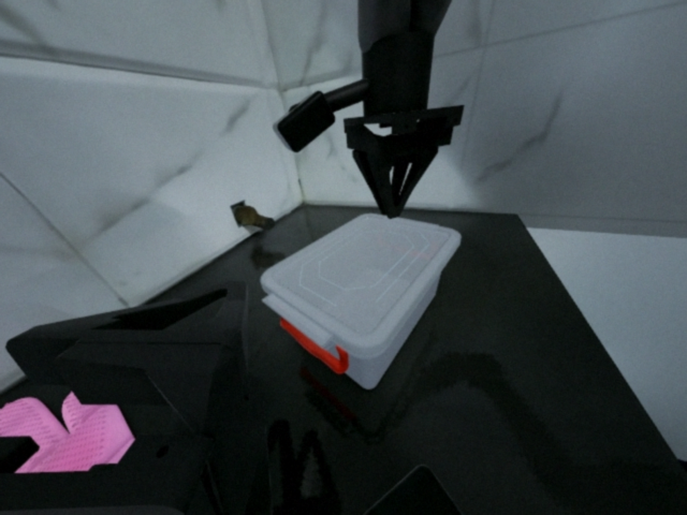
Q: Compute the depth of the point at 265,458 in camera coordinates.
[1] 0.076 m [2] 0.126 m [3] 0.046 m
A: 2
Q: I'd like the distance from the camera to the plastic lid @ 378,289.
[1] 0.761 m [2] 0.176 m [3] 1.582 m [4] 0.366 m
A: 2
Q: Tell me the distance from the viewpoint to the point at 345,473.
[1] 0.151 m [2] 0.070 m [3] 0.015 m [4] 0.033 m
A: 1
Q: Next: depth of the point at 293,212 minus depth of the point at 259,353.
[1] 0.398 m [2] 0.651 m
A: 1
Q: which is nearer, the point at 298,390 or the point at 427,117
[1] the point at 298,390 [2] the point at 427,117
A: 2
